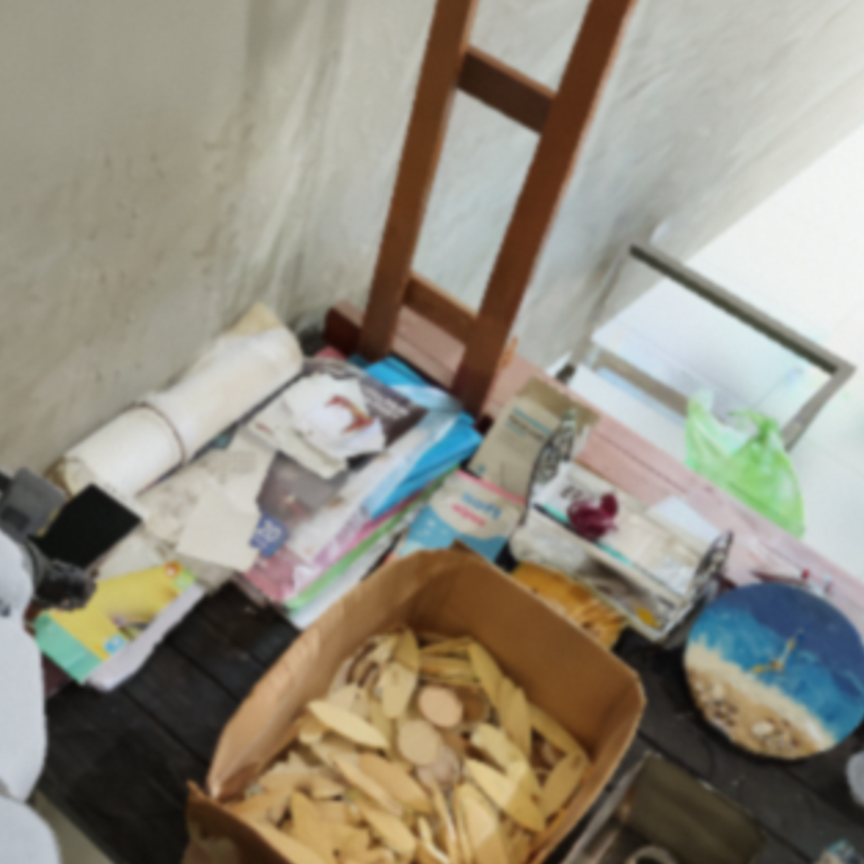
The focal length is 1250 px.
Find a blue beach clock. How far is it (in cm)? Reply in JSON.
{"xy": [804, 672], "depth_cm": 139.5}
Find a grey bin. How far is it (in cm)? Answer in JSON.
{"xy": [705, 837], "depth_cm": 123.6}
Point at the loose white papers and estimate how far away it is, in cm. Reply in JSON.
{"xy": [235, 502], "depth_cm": 145.3}
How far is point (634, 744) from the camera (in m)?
1.370
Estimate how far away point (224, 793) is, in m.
1.169
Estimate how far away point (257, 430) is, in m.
1.529
